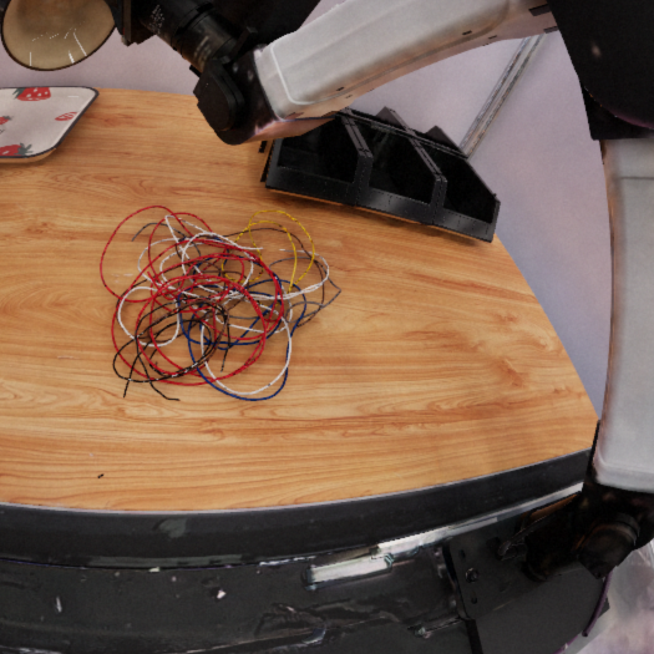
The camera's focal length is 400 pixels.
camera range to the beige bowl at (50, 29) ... 27.4 centimetres
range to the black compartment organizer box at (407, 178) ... 59.3 centimetres
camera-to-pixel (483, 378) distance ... 41.9 centimetres
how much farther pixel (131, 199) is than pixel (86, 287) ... 8.9 centimetres
